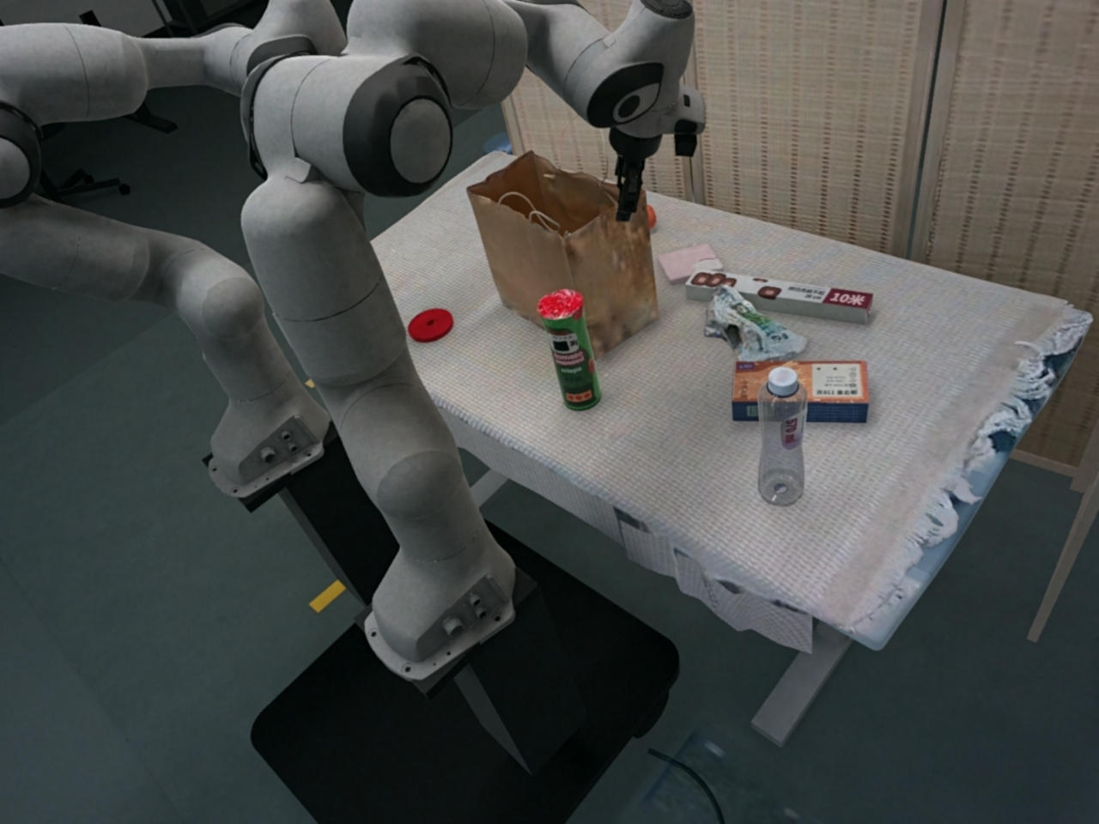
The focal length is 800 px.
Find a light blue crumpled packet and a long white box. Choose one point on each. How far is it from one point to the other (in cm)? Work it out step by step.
Light blue crumpled packet: pixel (780, 342), depth: about 133.9 cm
Long white box: pixel (848, 308), depth: about 134.6 cm
Gap across the image: about 13.1 cm
Depth gap = 134.6 - 133.9 = 0.7 cm
Total distance = sqrt(gap across the image^2 + depth gap^2) = sqrt(13.1^2 + 0.7^2) = 13.1 cm
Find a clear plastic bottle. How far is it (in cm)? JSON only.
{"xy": [776, 425], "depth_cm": 101.6}
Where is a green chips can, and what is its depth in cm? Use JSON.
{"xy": [573, 333], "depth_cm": 122.7}
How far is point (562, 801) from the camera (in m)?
1.46
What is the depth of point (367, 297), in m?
0.74
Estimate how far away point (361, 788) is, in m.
1.55
